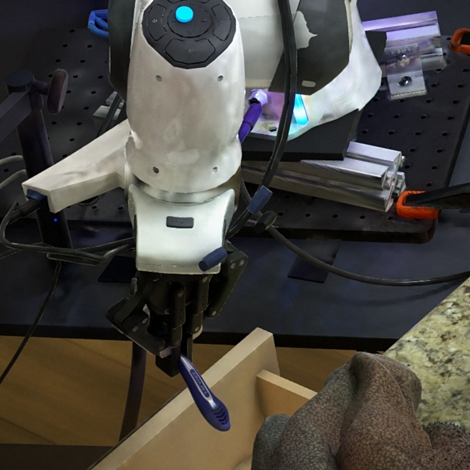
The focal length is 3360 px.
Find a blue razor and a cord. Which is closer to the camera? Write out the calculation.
Blue razor: at (194, 382), depth ≈ 265.3 cm
Cord: at (292, 248), depth ≈ 295.3 cm
Comparison: 265.3 < 295.3
Closer: blue razor
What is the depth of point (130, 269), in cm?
303.1
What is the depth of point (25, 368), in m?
4.102
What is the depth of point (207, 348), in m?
4.078
